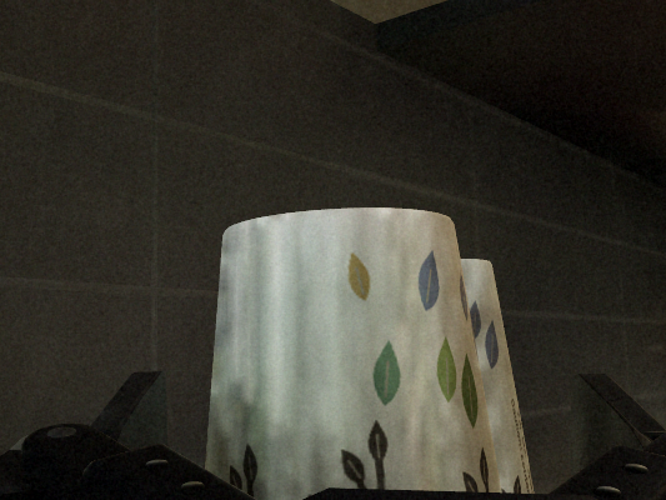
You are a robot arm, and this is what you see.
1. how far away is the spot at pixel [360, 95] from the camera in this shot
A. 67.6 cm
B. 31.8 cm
A
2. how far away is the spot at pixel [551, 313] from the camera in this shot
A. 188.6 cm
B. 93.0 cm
B
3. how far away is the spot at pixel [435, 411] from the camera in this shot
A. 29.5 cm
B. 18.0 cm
B
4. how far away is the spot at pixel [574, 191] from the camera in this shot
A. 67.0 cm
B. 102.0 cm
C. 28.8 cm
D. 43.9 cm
B
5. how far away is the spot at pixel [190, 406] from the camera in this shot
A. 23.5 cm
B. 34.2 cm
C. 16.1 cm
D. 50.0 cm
D
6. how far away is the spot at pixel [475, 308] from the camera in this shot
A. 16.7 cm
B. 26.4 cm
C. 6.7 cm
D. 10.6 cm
B
